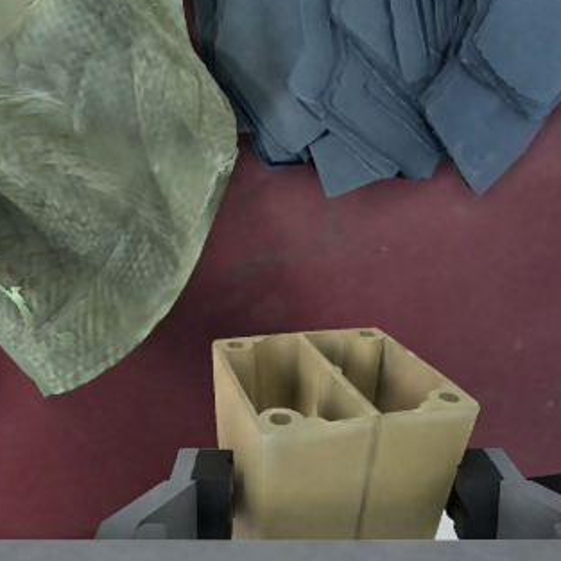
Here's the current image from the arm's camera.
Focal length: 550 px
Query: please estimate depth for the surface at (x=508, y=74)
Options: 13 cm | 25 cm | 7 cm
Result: 25 cm
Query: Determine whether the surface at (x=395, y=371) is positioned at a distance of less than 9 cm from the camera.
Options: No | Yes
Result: No
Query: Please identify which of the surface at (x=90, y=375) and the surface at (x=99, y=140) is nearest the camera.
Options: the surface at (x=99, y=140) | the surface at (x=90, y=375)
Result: the surface at (x=90, y=375)
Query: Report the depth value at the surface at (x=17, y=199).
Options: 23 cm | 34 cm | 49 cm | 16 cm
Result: 23 cm
